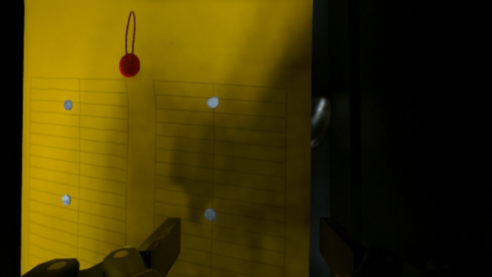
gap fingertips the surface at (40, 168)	0.18 m
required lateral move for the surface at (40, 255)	left
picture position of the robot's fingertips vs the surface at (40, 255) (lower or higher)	higher
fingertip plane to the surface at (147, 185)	0.01 m
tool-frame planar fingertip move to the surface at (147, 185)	left by 0.07 m, then up by 0.02 m
